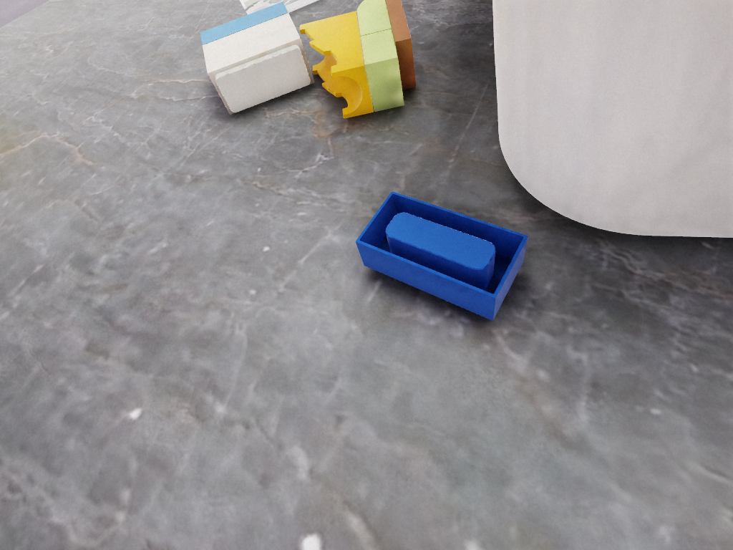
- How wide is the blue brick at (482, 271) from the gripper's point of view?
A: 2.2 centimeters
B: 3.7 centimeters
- B
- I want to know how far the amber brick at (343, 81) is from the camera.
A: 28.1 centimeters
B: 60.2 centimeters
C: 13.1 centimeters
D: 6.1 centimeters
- A
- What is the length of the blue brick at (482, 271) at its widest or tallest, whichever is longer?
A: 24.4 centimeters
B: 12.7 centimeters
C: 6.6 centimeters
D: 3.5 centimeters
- C
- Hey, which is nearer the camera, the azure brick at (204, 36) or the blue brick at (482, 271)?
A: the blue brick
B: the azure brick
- A
